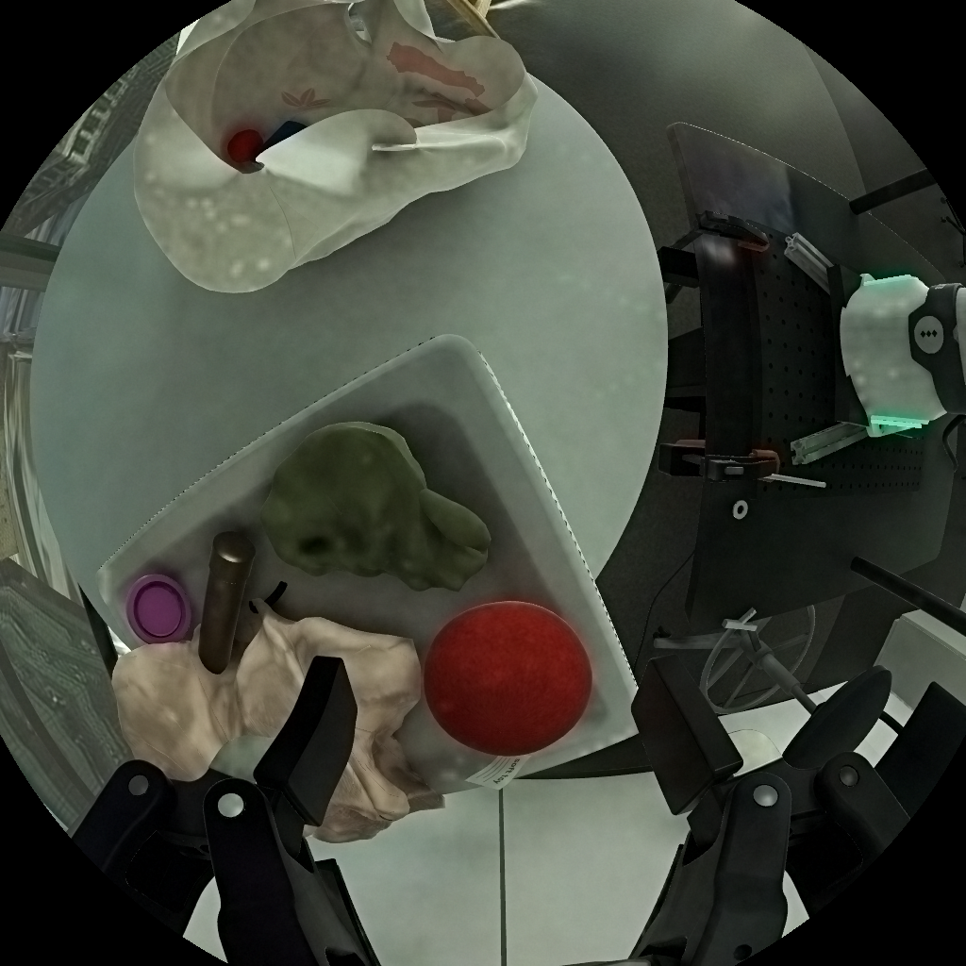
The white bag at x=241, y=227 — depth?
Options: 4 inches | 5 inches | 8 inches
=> 5 inches
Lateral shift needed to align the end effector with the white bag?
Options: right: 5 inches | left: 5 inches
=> left: 5 inches
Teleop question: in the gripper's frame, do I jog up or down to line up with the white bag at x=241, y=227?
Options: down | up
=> up
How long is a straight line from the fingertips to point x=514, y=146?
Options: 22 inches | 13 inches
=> 13 inches
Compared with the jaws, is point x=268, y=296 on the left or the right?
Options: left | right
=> left
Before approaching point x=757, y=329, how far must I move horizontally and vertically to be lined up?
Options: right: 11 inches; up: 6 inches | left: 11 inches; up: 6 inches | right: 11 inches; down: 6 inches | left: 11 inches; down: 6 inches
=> right: 11 inches; up: 6 inches
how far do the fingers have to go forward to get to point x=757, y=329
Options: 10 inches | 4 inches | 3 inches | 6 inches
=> 10 inches
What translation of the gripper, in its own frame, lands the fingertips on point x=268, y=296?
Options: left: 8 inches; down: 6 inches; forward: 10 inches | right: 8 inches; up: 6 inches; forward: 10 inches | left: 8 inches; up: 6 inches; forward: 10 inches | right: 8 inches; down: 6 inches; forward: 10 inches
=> left: 8 inches; up: 6 inches; forward: 10 inches
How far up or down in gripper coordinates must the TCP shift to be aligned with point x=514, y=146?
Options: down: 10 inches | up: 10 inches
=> up: 10 inches
